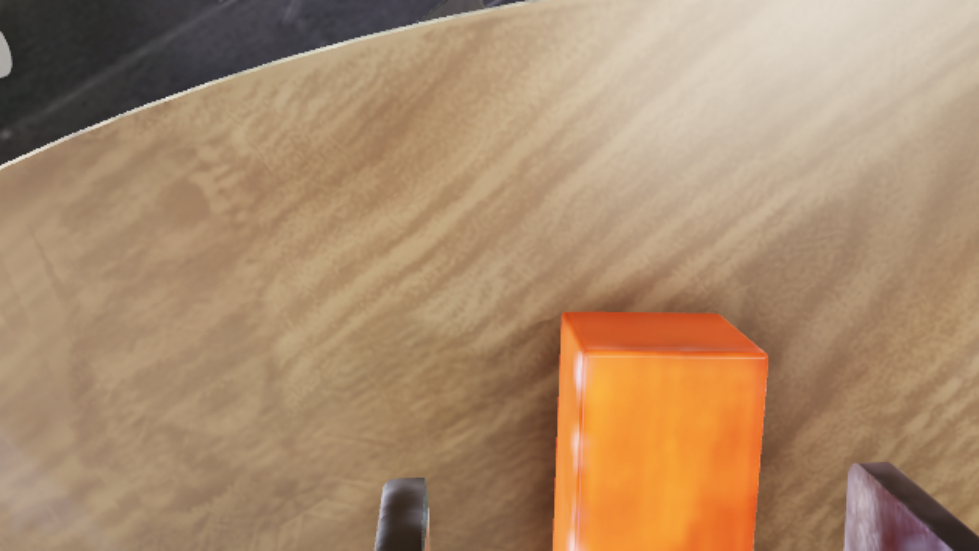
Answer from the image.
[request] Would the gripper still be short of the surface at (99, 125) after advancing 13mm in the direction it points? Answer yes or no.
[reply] Yes
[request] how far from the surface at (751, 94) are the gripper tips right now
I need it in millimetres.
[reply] 75mm
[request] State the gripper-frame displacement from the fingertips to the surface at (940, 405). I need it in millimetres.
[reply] Right 62mm; up 10mm; forward 23mm
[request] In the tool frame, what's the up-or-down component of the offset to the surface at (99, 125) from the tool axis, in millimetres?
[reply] Up 62mm
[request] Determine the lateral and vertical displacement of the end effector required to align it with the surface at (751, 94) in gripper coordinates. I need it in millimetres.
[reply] Right 23mm; up 67mm
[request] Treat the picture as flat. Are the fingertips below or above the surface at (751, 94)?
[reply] Below
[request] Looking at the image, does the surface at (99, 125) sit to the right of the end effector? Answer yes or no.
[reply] No
